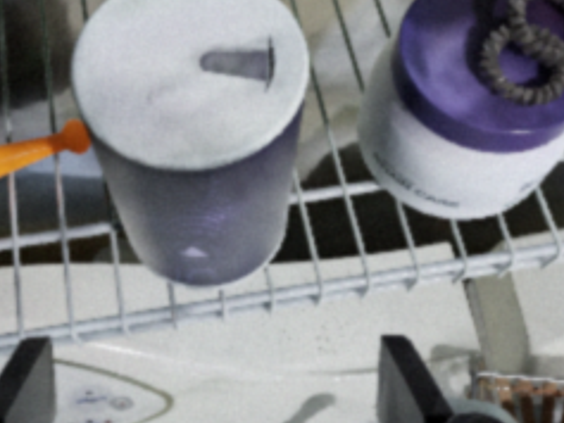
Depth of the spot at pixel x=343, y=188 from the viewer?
39.3 centimeters.
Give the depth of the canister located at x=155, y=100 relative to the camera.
24.6 centimeters.
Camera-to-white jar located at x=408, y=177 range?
36.2 centimeters.
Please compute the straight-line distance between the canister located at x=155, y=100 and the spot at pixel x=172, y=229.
6.2 centimeters.
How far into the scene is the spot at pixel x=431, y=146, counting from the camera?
33.7 centimeters.
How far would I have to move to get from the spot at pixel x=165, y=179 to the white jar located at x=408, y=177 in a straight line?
15.4 centimeters.
